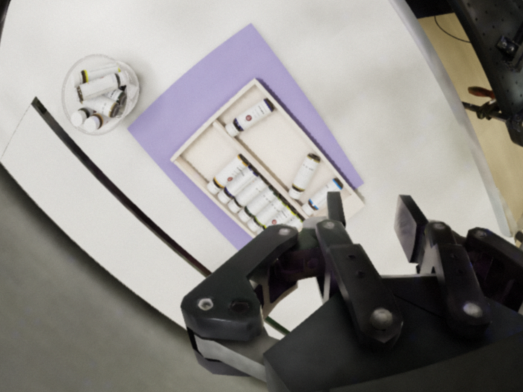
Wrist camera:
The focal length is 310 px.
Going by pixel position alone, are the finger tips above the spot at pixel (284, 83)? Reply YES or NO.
NO
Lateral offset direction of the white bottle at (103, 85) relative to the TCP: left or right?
left
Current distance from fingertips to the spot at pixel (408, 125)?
40.7 centimeters
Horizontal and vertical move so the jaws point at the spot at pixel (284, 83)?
7.5 centimeters left / 5.5 centimeters up
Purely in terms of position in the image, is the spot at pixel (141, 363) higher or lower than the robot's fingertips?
lower
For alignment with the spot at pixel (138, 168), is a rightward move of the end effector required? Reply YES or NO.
NO
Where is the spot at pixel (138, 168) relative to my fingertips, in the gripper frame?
32.4 centimeters left / 6.5 centimeters down / 29.0 centimeters forward
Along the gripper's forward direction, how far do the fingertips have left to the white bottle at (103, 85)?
22.1 centimeters
